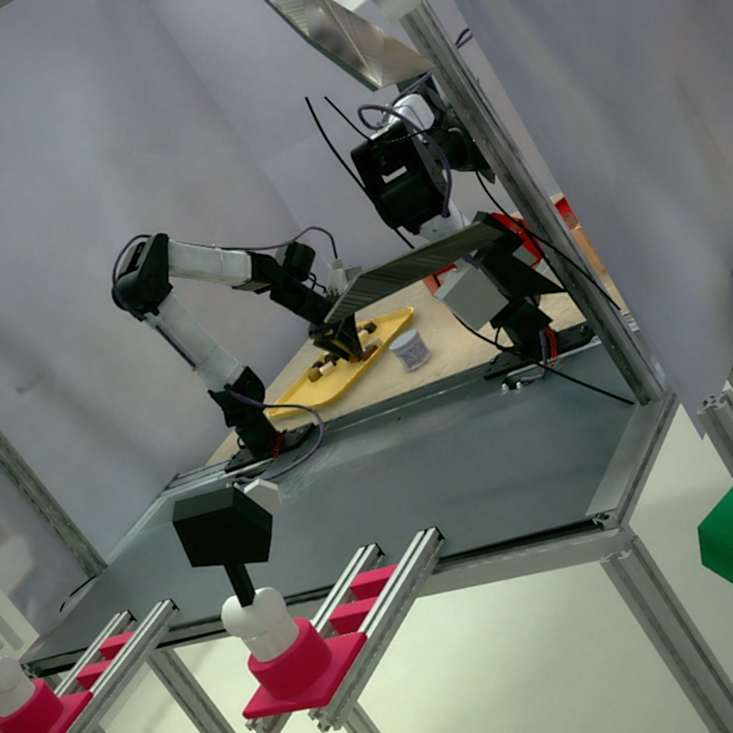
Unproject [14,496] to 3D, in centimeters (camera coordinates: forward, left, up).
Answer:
(239.9, 61.6, -22.8)

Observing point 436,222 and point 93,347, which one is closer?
point 436,222

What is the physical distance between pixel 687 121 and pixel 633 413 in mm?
497

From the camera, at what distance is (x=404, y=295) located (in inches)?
111.42

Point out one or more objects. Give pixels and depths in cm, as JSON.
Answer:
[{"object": "small round jar", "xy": [420, 349], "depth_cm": 238.7}]

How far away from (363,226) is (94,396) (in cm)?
81.5

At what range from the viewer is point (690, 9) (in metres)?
2.100

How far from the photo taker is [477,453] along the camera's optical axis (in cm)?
190.2

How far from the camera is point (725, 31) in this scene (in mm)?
2182

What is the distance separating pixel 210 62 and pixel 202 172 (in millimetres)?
255

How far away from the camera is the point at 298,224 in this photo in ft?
10.419

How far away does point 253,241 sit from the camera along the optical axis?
3.044m

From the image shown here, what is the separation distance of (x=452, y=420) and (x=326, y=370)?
62.3cm

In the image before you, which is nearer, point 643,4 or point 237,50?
point 643,4

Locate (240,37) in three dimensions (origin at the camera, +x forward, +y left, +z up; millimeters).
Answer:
(2967, 272, 712)

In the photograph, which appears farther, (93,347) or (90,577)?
(93,347)

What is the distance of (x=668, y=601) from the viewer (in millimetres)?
1586

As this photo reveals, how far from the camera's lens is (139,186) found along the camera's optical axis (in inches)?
111.83
